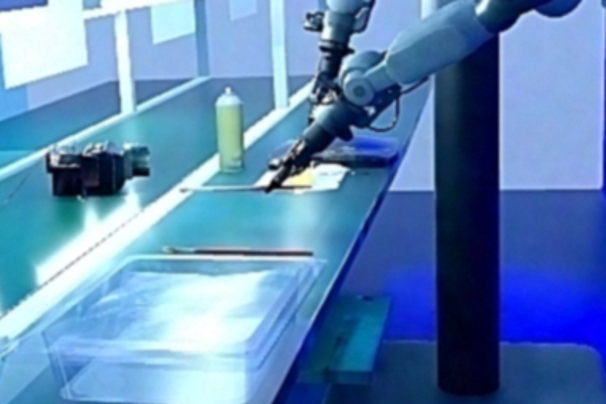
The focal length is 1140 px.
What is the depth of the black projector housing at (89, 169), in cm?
252.3
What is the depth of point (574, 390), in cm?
233.9
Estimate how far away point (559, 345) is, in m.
2.600
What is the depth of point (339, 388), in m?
2.417
